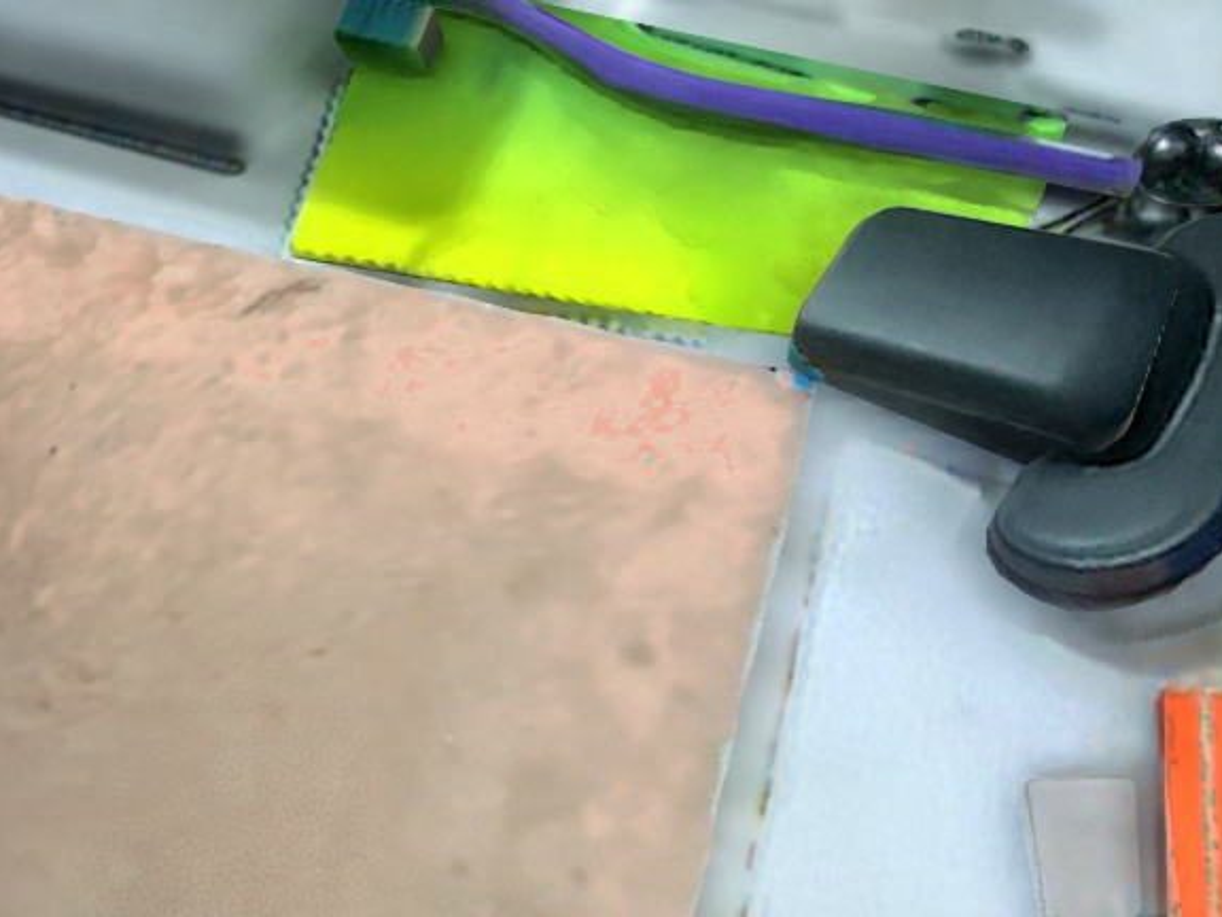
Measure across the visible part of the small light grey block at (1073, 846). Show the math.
Actual size ≈ 1.9 cm
Endpoints: (1027, 849), (1139, 844)
Size in the image = sqrt((1139 - 1027)^2 + (849 - 844)^2) = 112 px
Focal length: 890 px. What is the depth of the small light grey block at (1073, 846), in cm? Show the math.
Distance = focal length * actual size / size in the image = 890 * 1.9 / 112 = 15.1 cm
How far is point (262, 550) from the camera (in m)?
0.175
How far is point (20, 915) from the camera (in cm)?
15.7
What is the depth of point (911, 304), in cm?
16.4
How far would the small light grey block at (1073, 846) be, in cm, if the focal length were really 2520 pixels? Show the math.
Distance = focal length * actual size / size in the image = 2520 * 1.9 / 112 = 42.8 cm
